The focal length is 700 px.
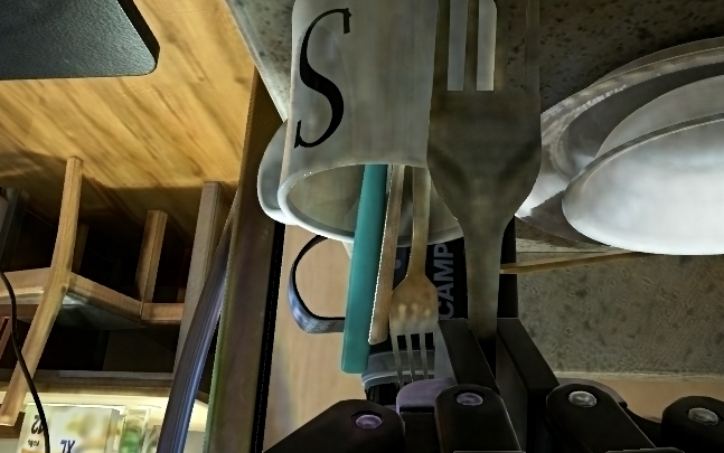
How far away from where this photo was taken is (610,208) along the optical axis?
1.457 ft

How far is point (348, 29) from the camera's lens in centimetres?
28.7

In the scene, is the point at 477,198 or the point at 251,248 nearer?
the point at 477,198

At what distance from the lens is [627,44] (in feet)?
1.16

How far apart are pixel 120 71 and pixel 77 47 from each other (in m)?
0.04

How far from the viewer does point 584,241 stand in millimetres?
489

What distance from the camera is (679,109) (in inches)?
13.46

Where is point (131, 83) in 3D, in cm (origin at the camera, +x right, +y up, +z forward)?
(-63.9, 39.7, 192.6)

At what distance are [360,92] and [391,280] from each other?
10.5 centimetres

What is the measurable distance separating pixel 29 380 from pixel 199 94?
1.52 m

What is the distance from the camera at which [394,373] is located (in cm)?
41.4

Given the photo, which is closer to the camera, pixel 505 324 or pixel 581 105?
pixel 505 324

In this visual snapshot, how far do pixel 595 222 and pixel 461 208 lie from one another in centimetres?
30.4

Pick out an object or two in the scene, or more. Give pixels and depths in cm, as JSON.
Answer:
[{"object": "fork", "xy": [494, 144], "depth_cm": 16.1}, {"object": "teal utensil", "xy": [377, 194], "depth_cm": 33.1}, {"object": "metal utensil", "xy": [410, 307], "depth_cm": 35.3}]

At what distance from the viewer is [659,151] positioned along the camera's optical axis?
433 mm

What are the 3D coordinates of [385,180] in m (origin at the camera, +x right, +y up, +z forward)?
(0.011, 0.022, 0.331)

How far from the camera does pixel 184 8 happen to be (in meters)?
1.62

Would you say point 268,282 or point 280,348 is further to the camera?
point 268,282
